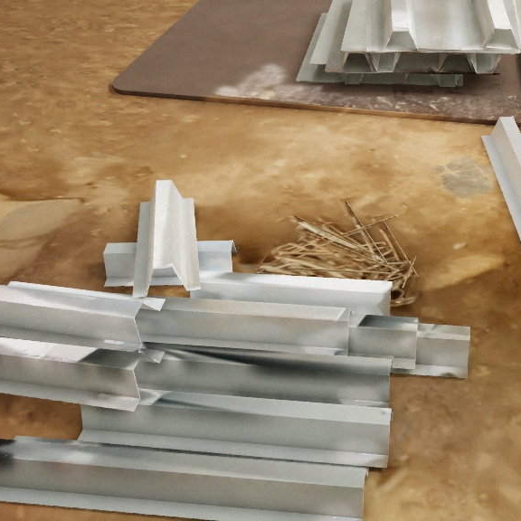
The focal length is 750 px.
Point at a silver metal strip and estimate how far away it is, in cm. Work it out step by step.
Position in the image: (176, 243)
Opposite edges: (137, 239), (196, 234)
Span in the image = √((196 - 137)² + (239 - 234)²) = 59 px
Actual span ≈ 7.7 cm
Depth = focal length × actual span / span in the image = 750 × 7.7 / 59 = 97.9 cm
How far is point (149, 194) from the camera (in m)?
1.14
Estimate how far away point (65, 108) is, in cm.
135.6
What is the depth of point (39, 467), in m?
0.74
